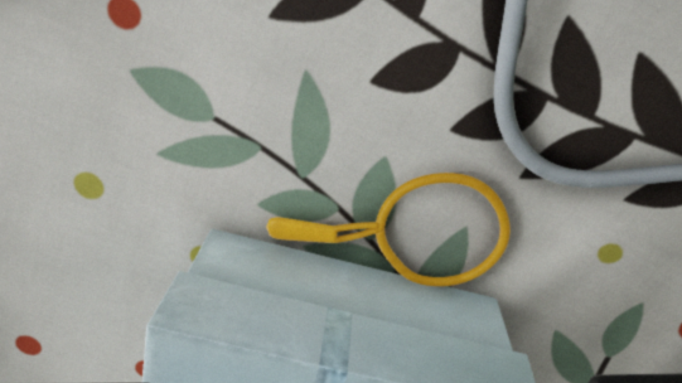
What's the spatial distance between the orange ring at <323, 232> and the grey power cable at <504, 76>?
The distance is about 4.1 inches.
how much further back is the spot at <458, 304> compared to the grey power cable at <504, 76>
The spot at <458, 304> sits 2.1 inches further back.
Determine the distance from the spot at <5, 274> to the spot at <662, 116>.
12.5 inches
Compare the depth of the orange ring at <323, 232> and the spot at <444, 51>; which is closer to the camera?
The spot at <444, 51>, by the look of it.
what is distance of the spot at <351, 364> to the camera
I'd estimate 7.6 inches.
